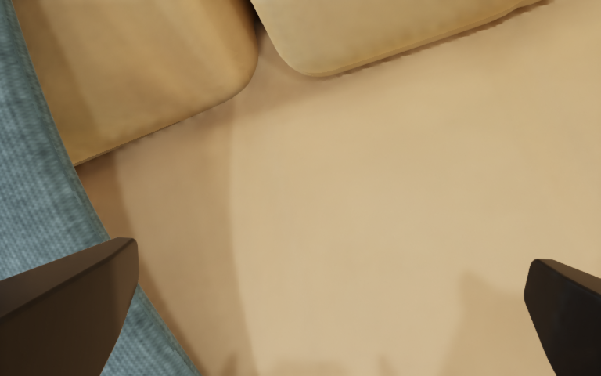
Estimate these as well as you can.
Would the surface at (157, 149) be more than 0.3 m from the camera in this shot?
Answer:
yes
Camera-to-surface at (92, 9) range?
Answer:
0.366 m
Need the farther of the surface at (80, 269) and the surface at (482, 83) from the camera.
Answer:
the surface at (482, 83)
So how far away from us is the surface at (453, 198) in this picture?
Answer:
0.350 m
The surface at (220, 306) is less than 0.7 m from camera, true?
Answer:
yes
Depth of the surface at (361, 273) from the viewer?
Answer:
0.351 m
what is distance between the surface at (80, 269) and the surface at (361, 273)
Answer:
0.281 m
